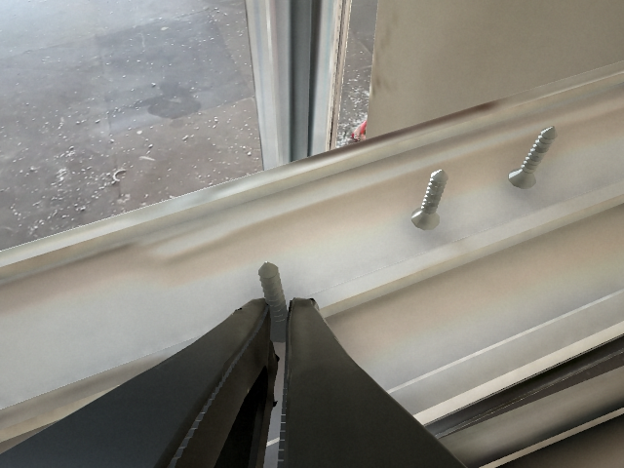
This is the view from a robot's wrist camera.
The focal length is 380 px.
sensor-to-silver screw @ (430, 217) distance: 99 millimeters
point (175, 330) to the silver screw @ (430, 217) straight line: 70 millimeters
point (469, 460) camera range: 70 millimeters
